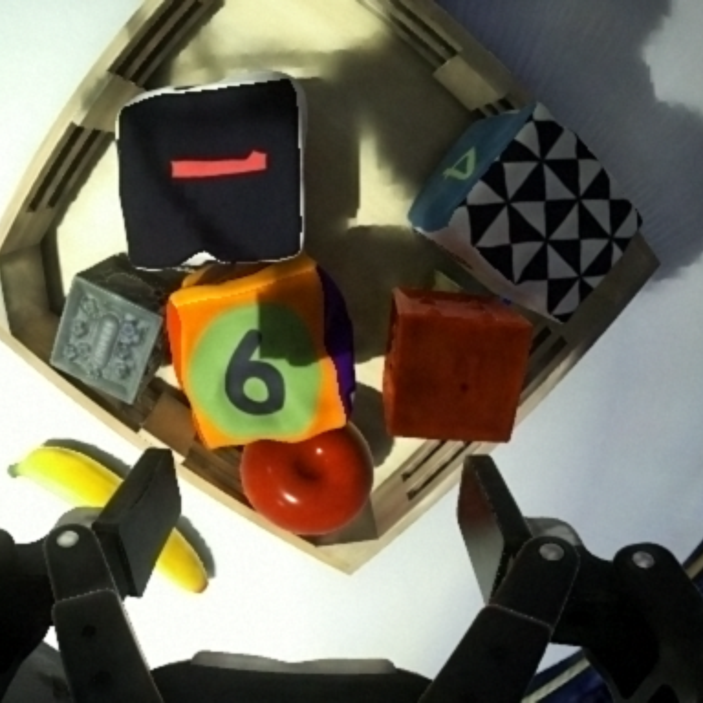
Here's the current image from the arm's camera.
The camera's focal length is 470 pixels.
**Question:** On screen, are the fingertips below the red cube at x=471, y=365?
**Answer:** yes

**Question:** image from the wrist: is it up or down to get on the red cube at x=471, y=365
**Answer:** up

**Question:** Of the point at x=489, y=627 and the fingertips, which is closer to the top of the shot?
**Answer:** the fingertips

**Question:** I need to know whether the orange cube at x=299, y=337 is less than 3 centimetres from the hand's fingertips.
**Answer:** no

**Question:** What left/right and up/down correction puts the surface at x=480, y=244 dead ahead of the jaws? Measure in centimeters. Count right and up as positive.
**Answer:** +6.5, +5.6

